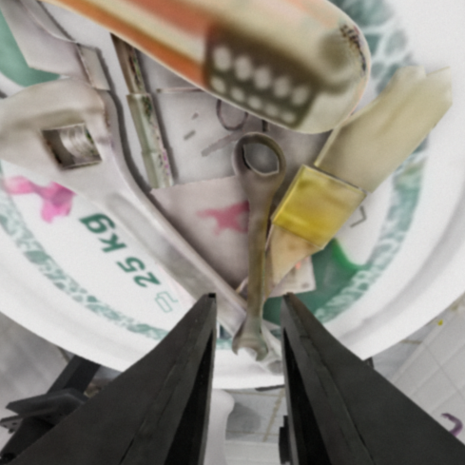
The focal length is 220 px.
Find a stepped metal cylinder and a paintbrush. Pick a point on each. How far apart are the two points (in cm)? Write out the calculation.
Stepped metal cylinder: pixel (146, 114), depth: about 8.9 cm
Paintbrush: pixel (403, 119), depth: about 8.6 cm
Difference across the image: about 10.2 cm
Depth difference = 8.9 - 8.6 = 0.3 cm
Straight-line distance = sqrt(difference across the image^2 + depth difference^2) = sqrt(10.2^2 + 0.3^2) = 10.2 cm
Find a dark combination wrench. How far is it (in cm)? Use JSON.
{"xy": [265, 189], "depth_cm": 10.7}
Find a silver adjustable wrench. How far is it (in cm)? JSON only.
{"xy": [29, 137], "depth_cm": 9.0}
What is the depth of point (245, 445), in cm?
115.7
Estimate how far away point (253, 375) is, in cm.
18.3
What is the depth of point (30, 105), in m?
0.08
